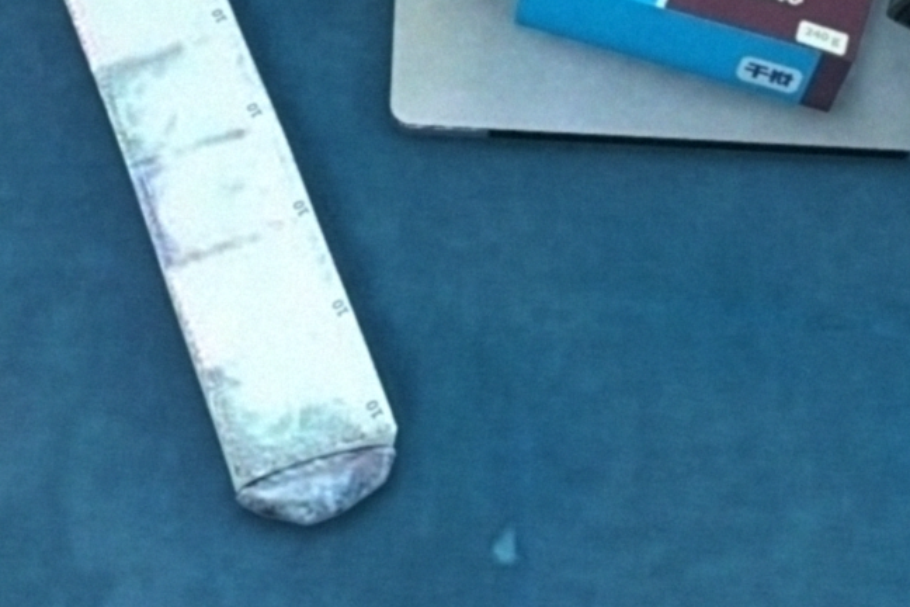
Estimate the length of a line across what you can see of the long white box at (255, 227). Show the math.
Real size ≈ 7.8 cm
Edges: (158, 261), (313, 208)
Size in the image = √((313 − 158)² + (261 − 208)²) = 164 px
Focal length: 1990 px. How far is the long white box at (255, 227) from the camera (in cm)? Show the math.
Distance = focal length × real size / size in the image = 1990 × 7.8 / 164 = 94.6 cm
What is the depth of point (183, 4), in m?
0.983
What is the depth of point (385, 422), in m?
0.915
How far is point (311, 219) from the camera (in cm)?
94.7
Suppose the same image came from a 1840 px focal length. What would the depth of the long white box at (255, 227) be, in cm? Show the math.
Distance = focal length × real size / size in the image = 1840 × 7.8 / 164 = 87.5 cm
